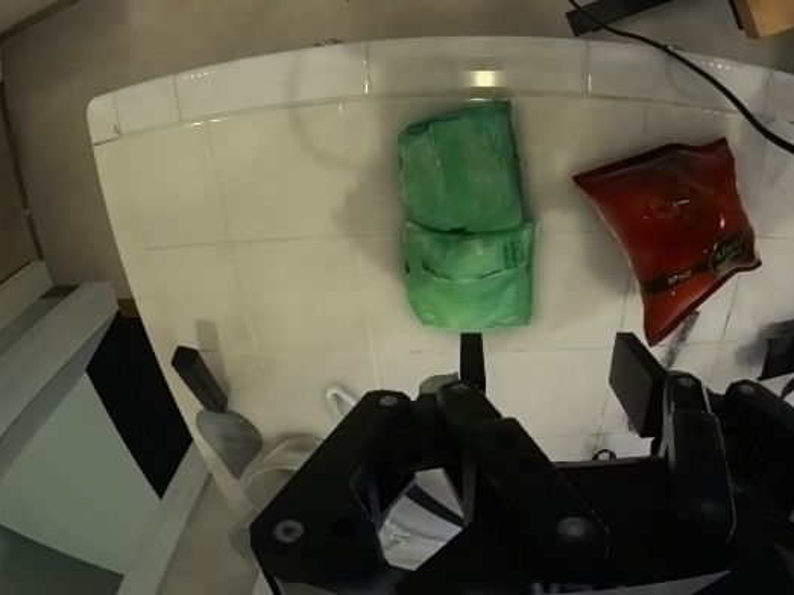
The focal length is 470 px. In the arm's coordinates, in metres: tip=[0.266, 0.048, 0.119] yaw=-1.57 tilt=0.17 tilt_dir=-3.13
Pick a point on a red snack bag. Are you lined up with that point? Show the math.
Red snack bag: pixel (685, 236)
Where the gripper would land: (506, 204)
Gap right in the image ≈ 0.112 m
Gap up in the image ≈ 0.002 m
Image right, in the arm's axes = (cos(yaw), sin(yaw)) = (cos(-1.57), sin(-1.57)) = (0.001, -1.000)
Image up, in the arm's axes = (-sin(yaw), cos(yaw)) = (1.000, 0.001)
Move = gap right * image right + gap up * image up = 0.112 * (0.001, -1.000) + 0.002 * (1.000, 0.001) = (0.002, -0.112) m
Target = tip + move = (0.266, 0.048) + (0.002, -0.112) = (0.268, -0.064) m
Length of the move = sqrt(0.002^2 + (-0.112)^2) = 0.112 m
Lined up (within 0.02 m)? 0.112 >= 0.02, so no
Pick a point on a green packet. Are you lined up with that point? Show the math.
Green packet: pixel (489, 237)
Where the gripper would land: (506, 204)
Gap right in the image ≈ -0.012 m
Gap up in the image ≈ -0.025 m
Image right, in the arm's axes = (cos(yaw), sin(yaw)) = (cos(-1.57), sin(-1.57)) = (0.001, -1.000)
Image up, in the arm's axes = (-sin(yaw), cos(yaw)) = (1.000, 0.001)
Move = gap right * image right + gap up * image up = -0.012 * (0.001, -1.000) + (-0.025) * (1.000, 0.001) = (-0.025, 0.012) m
Target = tip + move = (0.266, 0.048) + (-0.025, 0.012) = (0.241, 0.060) m
Length of the move = sqrt((-0.025)^2 + 0.012^2) = 0.028 m
Lined up (within 0.02 m)? 0.028 >= 0.02, so no
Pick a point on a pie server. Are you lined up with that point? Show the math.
Pie server: pixel (240, 447)
Where the gripper would land: (506, 204)
Gap right in the image ≈ -0.285 m
Gap up in the image ≈ -0.279 m
Image right, in the arm's axes = (cos(yaw), sin(yaw)) = (cos(-1.57), sin(-1.57)) = (0.001, -1.000)
Image up, in the arm's axes = (-sin(yaw), cos(yaw)) = (1.000, 0.001)
Move = gap right * image right + gap up * image up = -0.285 * (0.001, -1.000) + (-0.279) * (1.000, 0.001) = (-0.279, 0.285) m
Target = tip + move = (0.266, 0.048) + (-0.279, 0.285) = (-0.013, 0.333) m
Length of the move = sqrt((-0.279)^2 + 0.285^2) = 0.399 m
Lined up (within 0.02 m)? 0.399 >= 0.02, so no
